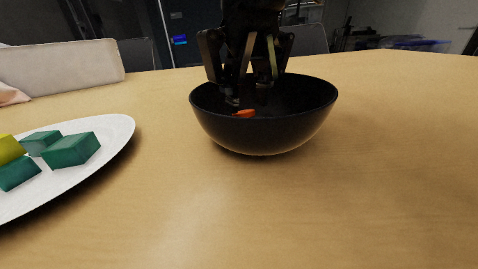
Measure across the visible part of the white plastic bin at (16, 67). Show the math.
Actual size ≈ 17.0 cm
Edges: (39, 43), (43, 96)
Size in pixels = √((43 - 39)² + (96 - 43)²) = 53 px
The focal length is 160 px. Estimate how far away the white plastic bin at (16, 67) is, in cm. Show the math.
Distance from the camera = focal length × actual size / size in pixels = 160 × 17.0 / 53 = 51.3 cm
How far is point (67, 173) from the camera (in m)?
0.187
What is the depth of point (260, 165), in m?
0.172
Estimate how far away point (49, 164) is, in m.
0.189
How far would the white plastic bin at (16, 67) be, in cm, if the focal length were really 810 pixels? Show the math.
Distance from the camera = focal length × actual size / size in pixels = 810 × 17.0 / 53 = 259.8 cm
